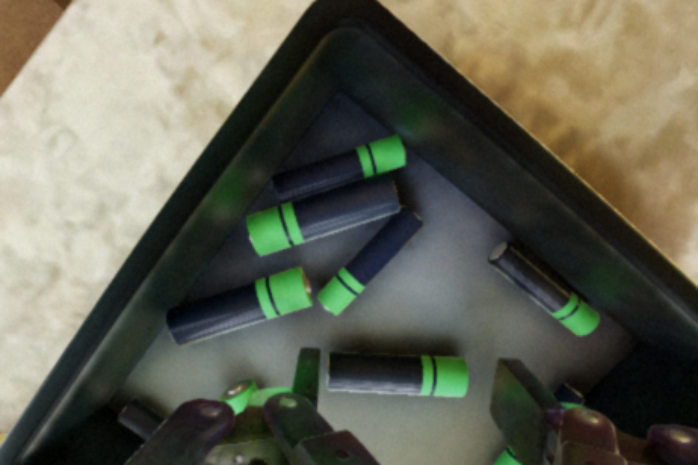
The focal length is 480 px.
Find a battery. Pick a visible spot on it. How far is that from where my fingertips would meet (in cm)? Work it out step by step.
Where the fingertips would meet: pixel (403, 373), depth ≈ 17.1 cm
Battery: pixel (342, 373), depth ≈ 16.8 cm
Ahead = object depth − fingertip depth = 16.8 − 17.1 = -0.3 cm
Right of the fingertips ≈ -2.2 cm
Down from the fingertips ≈ 0.0 cm
Distance = √(ahead² + right² + down²) = √((-0.3)² + (-2.2)² + 0.0²) = 2.2 cm
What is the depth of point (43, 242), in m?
0.178
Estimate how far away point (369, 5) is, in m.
0.113
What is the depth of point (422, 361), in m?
0.171
